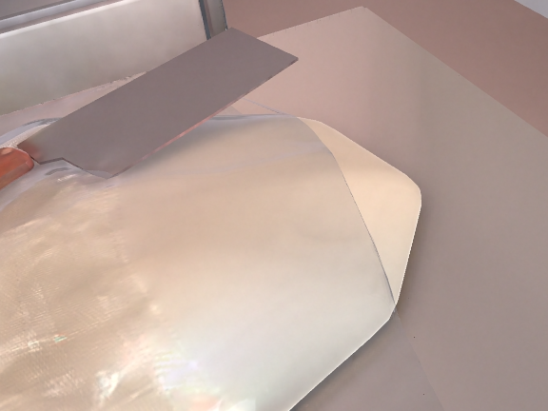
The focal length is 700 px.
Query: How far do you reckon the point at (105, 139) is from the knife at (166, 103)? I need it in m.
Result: Approx. 0.050 m
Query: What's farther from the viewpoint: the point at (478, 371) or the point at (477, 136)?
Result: The point at (477, 136)
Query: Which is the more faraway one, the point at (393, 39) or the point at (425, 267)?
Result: The point at (393, 39)
